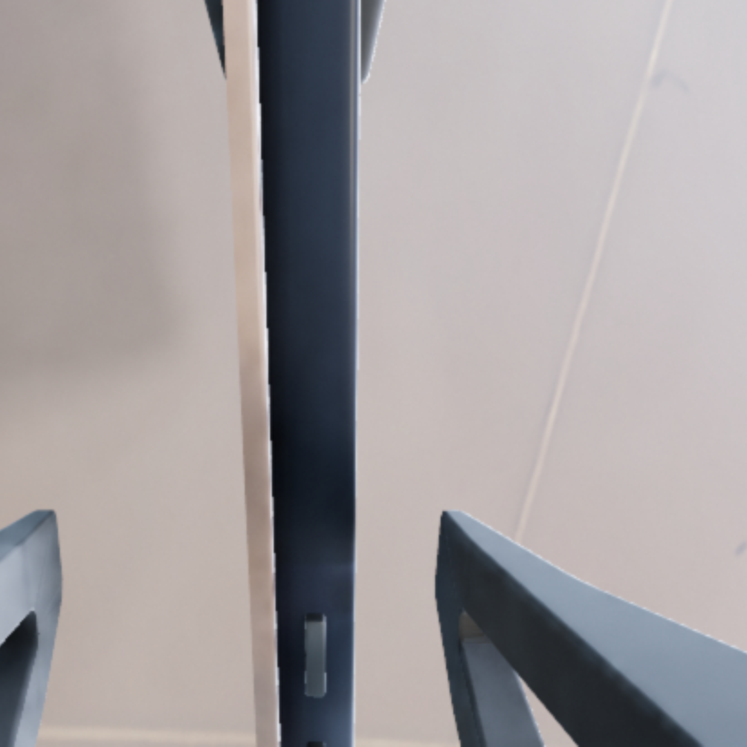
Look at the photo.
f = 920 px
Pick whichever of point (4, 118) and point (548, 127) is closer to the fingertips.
point (4, 118)
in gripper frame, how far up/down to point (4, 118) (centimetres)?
1.4 centimeters up
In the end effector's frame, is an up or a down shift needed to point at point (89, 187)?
down
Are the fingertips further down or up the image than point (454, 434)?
down
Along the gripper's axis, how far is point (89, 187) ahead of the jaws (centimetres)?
26.5 centimeters
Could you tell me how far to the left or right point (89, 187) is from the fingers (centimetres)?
6.8 centimeters to the left
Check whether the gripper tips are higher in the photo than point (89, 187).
no
